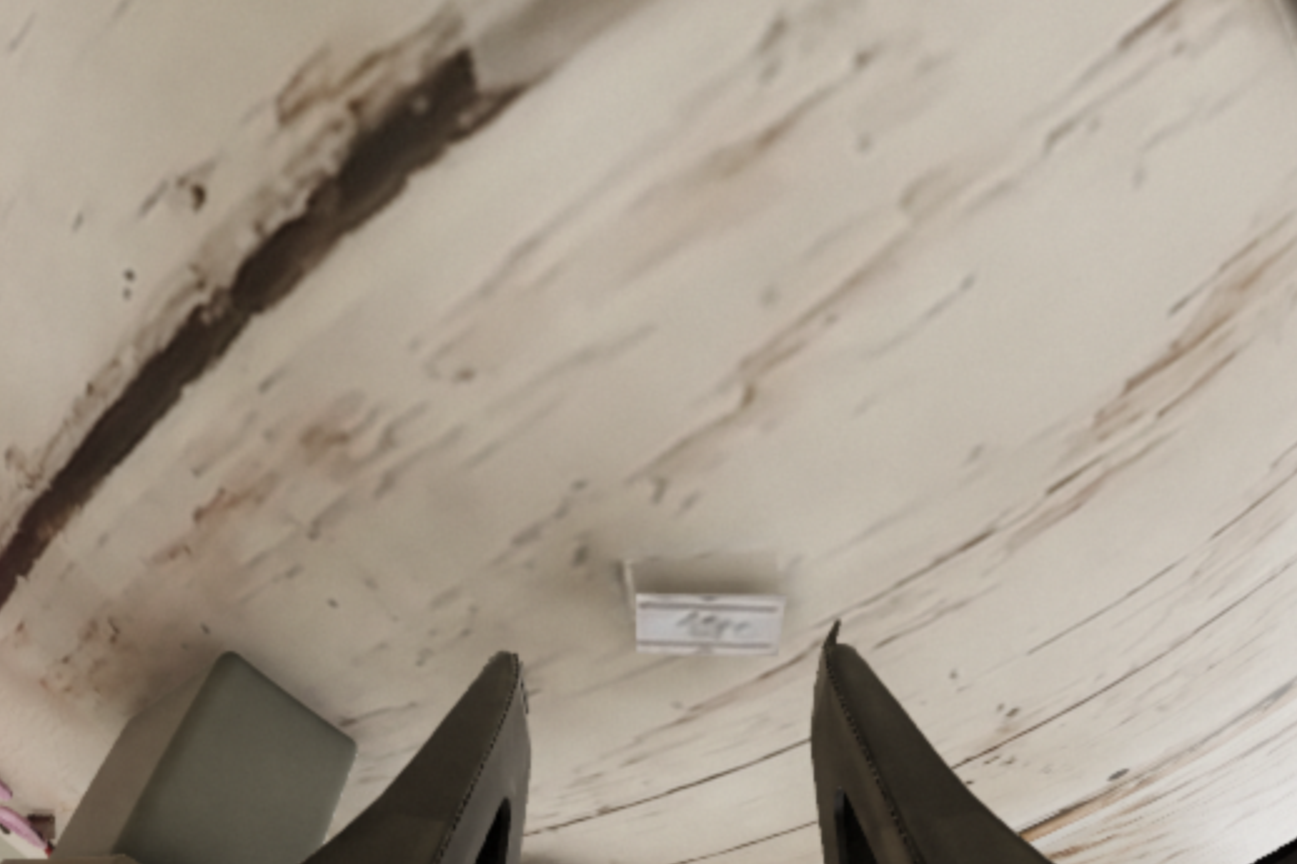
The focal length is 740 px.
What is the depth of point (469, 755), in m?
0.067
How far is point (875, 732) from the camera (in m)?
0.069
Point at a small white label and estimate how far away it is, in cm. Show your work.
Location: (657, 614)
Endpoints: (636, 624), (781, 624)
Span in pixels = 781 - 636 = 145 px
True span ~ 2.1 cm
Distance = focal length * true span / span in pixels = 740 * 2.1 / 145 = 10.7 cm
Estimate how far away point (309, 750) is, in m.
0.116
